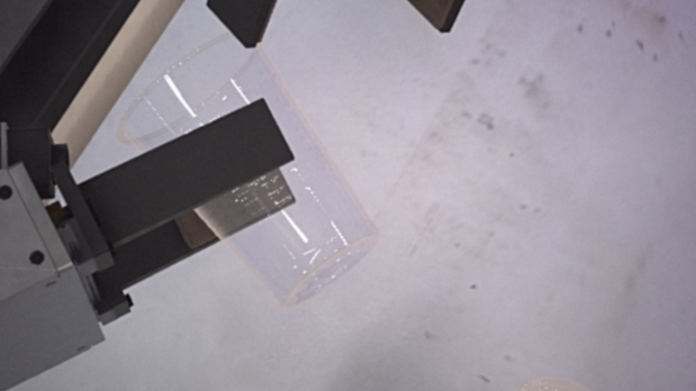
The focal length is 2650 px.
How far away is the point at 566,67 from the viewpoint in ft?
4.277

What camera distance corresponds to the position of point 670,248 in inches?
50.24

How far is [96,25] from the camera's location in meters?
1.822

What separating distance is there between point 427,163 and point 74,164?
17.1 cm

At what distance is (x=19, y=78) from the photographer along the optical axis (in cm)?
180.9

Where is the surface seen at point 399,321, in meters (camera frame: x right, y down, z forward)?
(0.025, 0.060, 1.262)

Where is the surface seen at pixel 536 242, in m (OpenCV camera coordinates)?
(0.091, 0.022, 1.276)

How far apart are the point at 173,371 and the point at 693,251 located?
256mm

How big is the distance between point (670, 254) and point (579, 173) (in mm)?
59

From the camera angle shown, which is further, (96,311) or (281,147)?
(96,311)

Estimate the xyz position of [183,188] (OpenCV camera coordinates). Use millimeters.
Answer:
(-61, -3, 980)

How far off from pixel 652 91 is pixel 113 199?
0.404 m

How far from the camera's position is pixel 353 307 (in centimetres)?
126.4

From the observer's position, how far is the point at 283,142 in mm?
988

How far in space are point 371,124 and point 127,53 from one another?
0.424ft

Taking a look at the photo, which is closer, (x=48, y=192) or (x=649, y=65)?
(x=48, y=192)

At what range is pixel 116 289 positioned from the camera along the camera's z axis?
1.044m

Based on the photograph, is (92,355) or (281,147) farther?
(92,355)

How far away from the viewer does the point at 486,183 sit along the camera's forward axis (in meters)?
1.284

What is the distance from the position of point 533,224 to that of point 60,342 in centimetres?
31.5

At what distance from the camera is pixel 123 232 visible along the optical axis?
0.975 metres

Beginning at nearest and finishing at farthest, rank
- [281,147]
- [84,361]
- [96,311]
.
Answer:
[281,147] < [96,311] < [84,361]

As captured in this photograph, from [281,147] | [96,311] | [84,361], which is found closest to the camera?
[281,147]
